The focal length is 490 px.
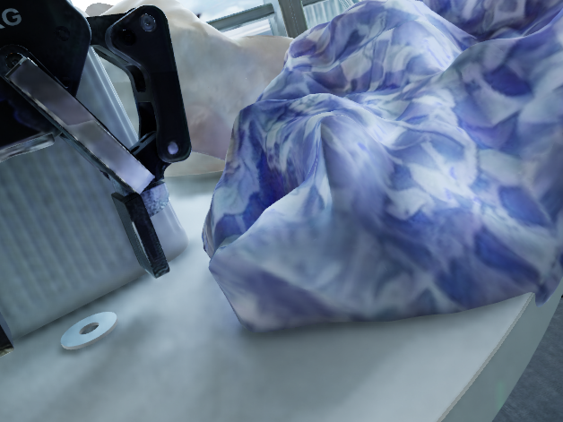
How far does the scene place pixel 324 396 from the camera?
0.135m

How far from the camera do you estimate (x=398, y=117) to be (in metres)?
0.193

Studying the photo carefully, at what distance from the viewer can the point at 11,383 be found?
0.618 feet

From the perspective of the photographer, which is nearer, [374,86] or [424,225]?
[424,225]

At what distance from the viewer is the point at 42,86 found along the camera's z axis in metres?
0.160

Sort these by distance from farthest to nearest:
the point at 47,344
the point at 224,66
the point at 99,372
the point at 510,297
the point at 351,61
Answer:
the point at 224,66
the point at 351,61
the point at 47,344
the point at 99,372
the point at 510,297

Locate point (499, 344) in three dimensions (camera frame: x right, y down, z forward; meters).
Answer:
(0.059, 0.036, 0.136)

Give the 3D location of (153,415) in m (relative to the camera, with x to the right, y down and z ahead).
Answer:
(-0.039, 0.062, 0.147)

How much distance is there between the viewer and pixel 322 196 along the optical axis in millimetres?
148

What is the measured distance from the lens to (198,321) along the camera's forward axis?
0.634 ft

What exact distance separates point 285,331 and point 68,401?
0.079m

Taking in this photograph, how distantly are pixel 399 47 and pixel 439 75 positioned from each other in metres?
0.030

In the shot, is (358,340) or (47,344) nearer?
(358,340)

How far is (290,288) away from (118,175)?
3.04 inches

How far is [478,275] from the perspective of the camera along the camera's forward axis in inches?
6.08

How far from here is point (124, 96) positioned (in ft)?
1.348

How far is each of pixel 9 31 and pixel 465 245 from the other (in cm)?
16.4
